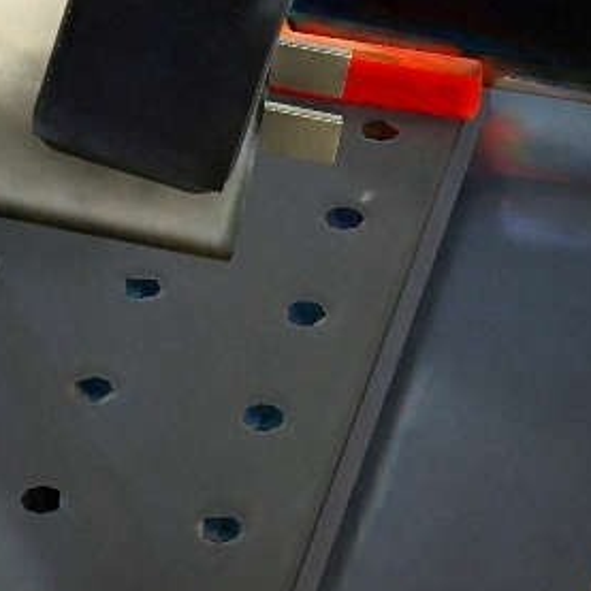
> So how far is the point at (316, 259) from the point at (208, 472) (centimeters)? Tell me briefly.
Somewhere around 5.4 cm.
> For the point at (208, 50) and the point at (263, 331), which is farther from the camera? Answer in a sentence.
The point at (263, 331) is further.
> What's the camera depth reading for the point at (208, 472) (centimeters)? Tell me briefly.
Roughly 54.5 cm from the viewpoint.
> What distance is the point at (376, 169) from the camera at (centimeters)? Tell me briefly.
Roughly 60.6 cm.
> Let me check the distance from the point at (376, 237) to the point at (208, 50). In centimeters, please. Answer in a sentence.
My estimate is 19.6 cm.
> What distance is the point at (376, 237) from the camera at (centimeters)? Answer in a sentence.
Its depth is about 59.1 cm.
